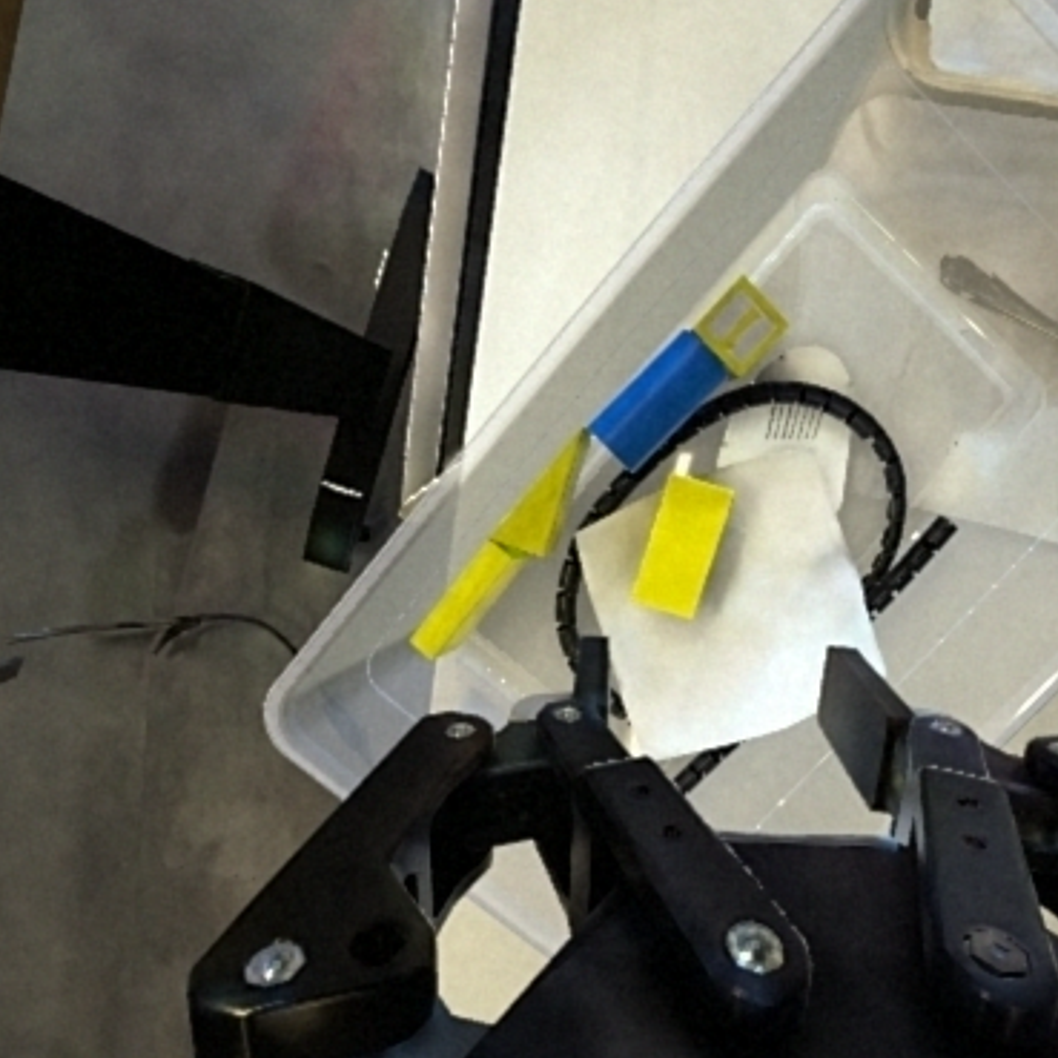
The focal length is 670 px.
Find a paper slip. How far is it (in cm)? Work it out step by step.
Pixel: (752, 437)
Endpoints: (729, 421), (845, 466)
Size in the image = √((845 − 729)² + (466 − 421)²) = 124 px
Physical size ≈ 6.0 cm
Depth = focal length × physical size / size in the image = 670 × 6.0 / 124 = 32.4 cm
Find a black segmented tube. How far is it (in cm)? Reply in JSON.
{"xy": [841, 405], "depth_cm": 30.0}
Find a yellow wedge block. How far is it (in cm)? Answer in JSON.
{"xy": [551, 488], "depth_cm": 28.9}
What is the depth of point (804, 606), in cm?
31.6
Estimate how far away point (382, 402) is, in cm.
102.4
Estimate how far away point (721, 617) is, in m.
0.326
